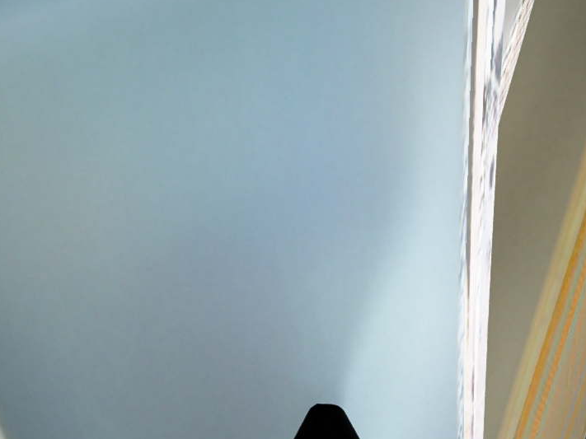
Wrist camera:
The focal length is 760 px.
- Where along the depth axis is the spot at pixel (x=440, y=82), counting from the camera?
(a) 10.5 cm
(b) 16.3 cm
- (a) 10.5 cm
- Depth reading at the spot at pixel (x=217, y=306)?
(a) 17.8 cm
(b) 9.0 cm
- (b) 9.0 cm
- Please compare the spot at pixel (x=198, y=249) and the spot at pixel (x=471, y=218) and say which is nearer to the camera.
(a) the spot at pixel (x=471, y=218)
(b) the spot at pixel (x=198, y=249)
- (b) the spot at pixel (x=198, y=249)
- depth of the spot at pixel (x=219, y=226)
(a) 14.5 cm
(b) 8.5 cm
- (b) 8.5 cm
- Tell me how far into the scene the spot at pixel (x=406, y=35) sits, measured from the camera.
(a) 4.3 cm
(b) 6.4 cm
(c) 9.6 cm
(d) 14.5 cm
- (c) 9.6 cm
